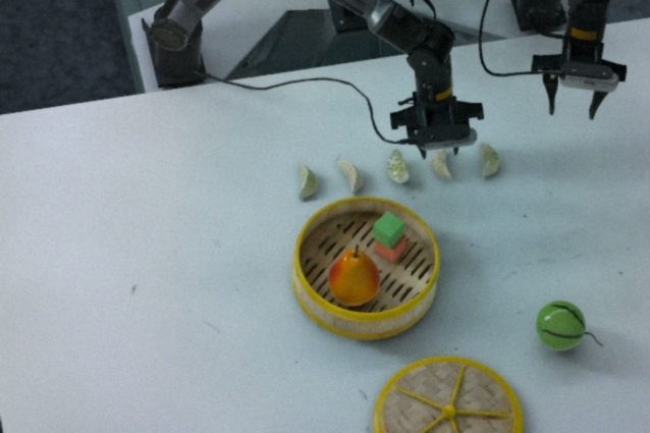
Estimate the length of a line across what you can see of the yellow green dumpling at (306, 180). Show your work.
Physical size ≈ 4.6 cm
Edge pixels: (306, 167), (307, 196)
Apparent size = √((307 − 306)² + (196 − 167)²) = 29 px
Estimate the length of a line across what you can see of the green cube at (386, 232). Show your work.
Physical size ≈ 4.7 cm
Edge pixels: (379, 242), (397, 217)
Apparent size = √((397 − 379)² + (242 − 217)²) = 31 px
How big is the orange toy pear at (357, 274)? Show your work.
Physical size ≈ 8.0 cm
Edge pixels: (335, 298), (372, 260)
Apparent size = √((372 − 335)² + (298 − 260)²) = 53 px
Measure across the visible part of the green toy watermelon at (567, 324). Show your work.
Physical size ≈ 7.2 cm
Edge pixels: (565, 300), (570, 348)
Apparent size = √((570 − 565)² + (348 − 300)²) = 48 px
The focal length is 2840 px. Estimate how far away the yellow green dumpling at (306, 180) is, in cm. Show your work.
Distance from the camera = focal length × physical size ÷ apparent size = 2840 × 4.6 ÷ 29 = 450.5 cm
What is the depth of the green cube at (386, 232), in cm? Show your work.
Distance from the camera = focal length × physical size ÷ apparent size = 2840 × 4.7 ÷ 31 = 430.6 cm
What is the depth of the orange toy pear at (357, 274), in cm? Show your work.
Distance from the camera = focal length × physical size ÷ apparent size = 2840 × 8.0 ÷ 53 = 428.7 cm
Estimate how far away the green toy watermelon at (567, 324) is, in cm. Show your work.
Distance from the camera = focal length × physical size ÷ apparent size = 2840 × 7.2 ÷ 48 = 426.0 cm
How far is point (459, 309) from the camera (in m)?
4.316
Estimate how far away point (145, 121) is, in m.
4.472
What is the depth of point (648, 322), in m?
4.326
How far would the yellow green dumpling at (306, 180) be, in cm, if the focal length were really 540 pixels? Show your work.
Distance from the camera = focal length × physical size ÷ apparent size = 540 × 4.6 ÷ 29 = 85.7 cm
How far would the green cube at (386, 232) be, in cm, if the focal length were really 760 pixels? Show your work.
Distance from the camera = focal length × physical size ÷ apparent size = 760 × 4.7 ÷ 31 = 115.2 cm
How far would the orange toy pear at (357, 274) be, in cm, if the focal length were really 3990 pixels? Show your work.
Distance from the camera = focal length × physical size ÷ apparent size = 3990 × 8.0 ÷ 53 = 602.3 cm
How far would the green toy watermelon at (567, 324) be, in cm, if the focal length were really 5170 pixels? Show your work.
Distance from the camera = focal length × physical size ÷ apparent size = 5170 × 7.2 ÷ 48 = 775.5 cm
